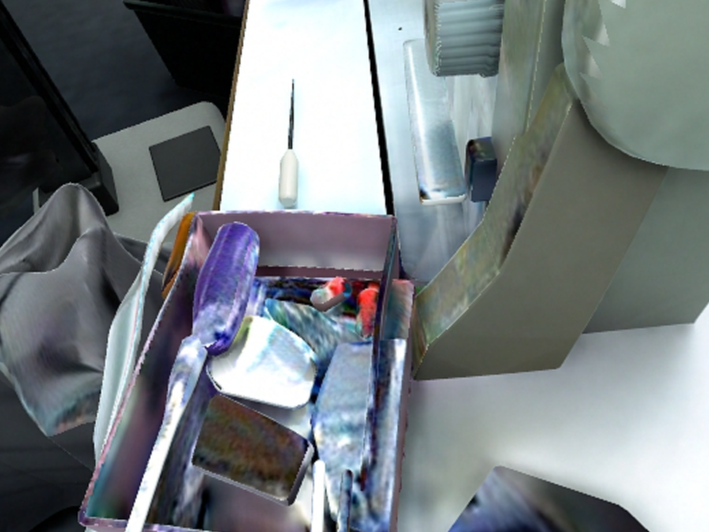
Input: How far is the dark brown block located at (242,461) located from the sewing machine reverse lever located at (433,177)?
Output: 0.13 m.
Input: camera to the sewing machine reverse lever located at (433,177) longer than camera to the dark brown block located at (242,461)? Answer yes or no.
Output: Yes.
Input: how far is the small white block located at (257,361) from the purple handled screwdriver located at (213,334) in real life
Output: 0.02 m.
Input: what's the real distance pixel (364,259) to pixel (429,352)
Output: 0.07 m.
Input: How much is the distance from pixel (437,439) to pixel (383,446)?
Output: 0.05 m.
